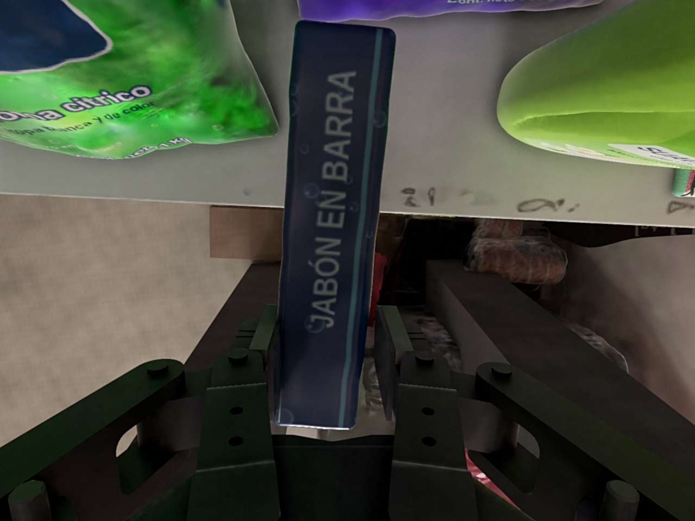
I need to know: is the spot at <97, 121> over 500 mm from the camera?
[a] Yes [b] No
[b] No
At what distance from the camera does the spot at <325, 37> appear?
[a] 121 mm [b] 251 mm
[a] 121 mm
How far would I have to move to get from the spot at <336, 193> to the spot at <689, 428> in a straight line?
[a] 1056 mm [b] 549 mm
[b] 549 mm
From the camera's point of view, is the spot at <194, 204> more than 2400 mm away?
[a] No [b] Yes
[a] No
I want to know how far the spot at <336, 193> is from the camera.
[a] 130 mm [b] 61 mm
[a] 130 mm
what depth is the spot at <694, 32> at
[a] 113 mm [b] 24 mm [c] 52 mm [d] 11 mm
[a] 113 mm
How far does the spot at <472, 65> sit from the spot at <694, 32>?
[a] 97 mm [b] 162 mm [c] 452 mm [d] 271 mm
[b] 162 mm
